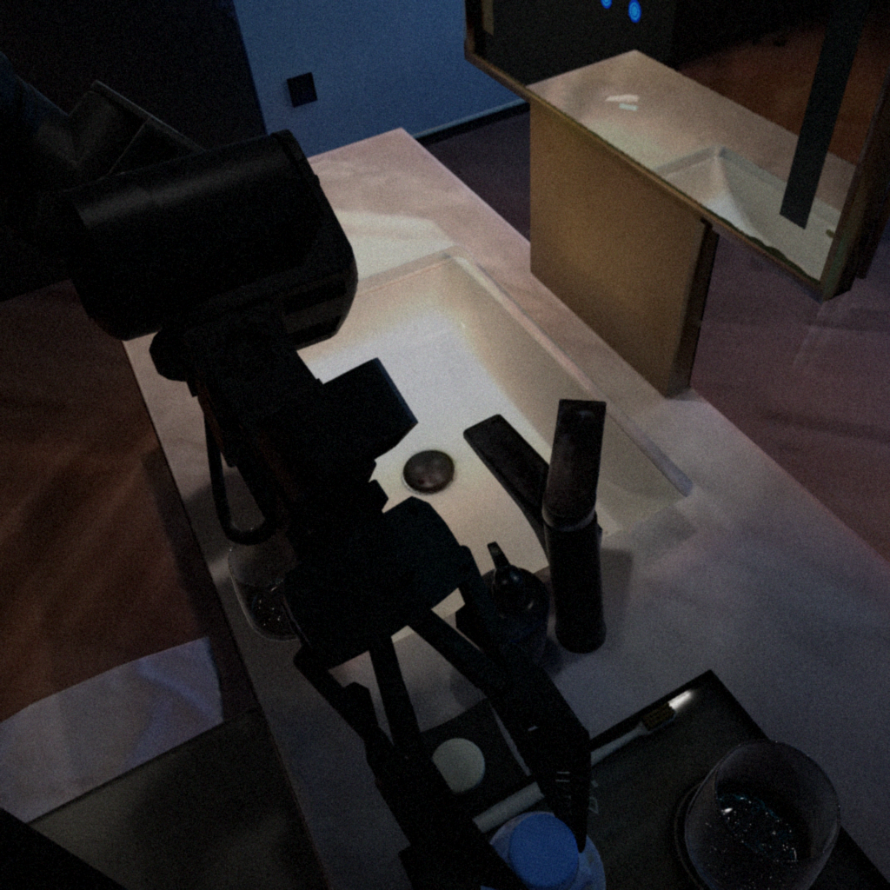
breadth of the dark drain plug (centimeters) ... 6.7
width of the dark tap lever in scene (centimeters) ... 3.9
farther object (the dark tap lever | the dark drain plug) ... dark drain plug
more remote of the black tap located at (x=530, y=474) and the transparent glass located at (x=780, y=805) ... black tap
